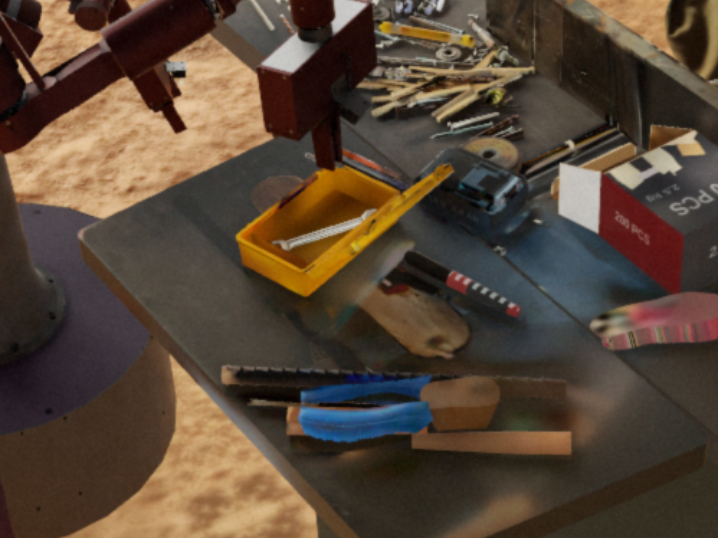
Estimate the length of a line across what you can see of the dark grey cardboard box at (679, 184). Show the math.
Physical size: about 16.0 cm
Edge pixels: (627, 258), (710, 141)
Size in pixels = sqrt((710 - 627)^2 + (258 - 141)^2) = 143 px
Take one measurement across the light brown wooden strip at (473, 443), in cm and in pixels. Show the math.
Physical size: about 15.8 cm
Edge pixels: (411, 443), (570, 443)
Size in pixels = 570 - 411 = 159 px
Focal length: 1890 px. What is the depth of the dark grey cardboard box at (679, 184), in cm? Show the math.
Distance from the camera = focal length * physical size / size in pixels = 1890 * 16.0 / 143 = 211.5 cm
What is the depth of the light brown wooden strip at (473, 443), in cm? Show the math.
Distance from the camera = focal length * physical size / size in pixels = 1890 * 15.8 / 159 = 187.8 cm
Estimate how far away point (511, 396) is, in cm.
195.3
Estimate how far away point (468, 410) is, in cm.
191.8
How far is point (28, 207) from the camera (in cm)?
323.5
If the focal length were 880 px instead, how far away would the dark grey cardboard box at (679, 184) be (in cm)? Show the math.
Distance from the camera = focal length * physical size / size in pixels = 880 * 16.0 / 143 = 98.5 cm
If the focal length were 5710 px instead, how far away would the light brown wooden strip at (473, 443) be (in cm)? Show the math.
Distance from the camera = focal length * physical size / size in pixels = 5710 * 15.8 / 159 = 567.4 cm
